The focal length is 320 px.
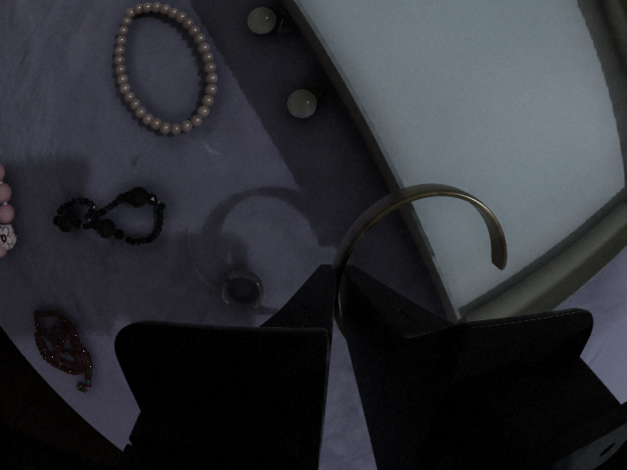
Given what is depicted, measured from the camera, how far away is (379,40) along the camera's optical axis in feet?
0.42

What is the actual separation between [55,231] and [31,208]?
2.5cm

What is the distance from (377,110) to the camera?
0.14m

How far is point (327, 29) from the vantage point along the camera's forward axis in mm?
126

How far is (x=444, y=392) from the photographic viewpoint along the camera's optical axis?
40 millimetres

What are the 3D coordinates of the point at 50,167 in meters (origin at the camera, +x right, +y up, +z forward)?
(-0.153, 0.039, 0.139)

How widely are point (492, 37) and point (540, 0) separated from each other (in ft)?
0.18

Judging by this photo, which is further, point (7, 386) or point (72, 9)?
point (7, 386)

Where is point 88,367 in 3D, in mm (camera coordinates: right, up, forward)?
(-163, -96, 178)

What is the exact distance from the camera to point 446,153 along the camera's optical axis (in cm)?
14.7

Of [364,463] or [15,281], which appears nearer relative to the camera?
[15,281]

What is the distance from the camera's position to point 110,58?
0.12 metres

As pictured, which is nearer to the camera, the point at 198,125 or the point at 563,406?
the point at 563,406

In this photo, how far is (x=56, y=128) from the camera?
0.435 feet

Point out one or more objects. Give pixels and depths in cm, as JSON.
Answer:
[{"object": "black bead bracelet", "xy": [69, 223], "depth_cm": 14.2}, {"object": "dark red bead necklace", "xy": [73, 342], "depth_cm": 17.2}, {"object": "cuff bangle", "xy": [385, 202], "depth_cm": 9.5}, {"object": "ring", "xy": [240, 306], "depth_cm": 16.5}, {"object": "small bead bracelet", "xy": [203, 109], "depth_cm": 13.2}, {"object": "pearl earring", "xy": [256, 23], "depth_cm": 11.6}]

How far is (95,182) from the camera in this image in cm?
14.4

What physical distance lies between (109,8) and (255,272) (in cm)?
16.8

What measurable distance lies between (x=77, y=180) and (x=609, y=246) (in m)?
0.33
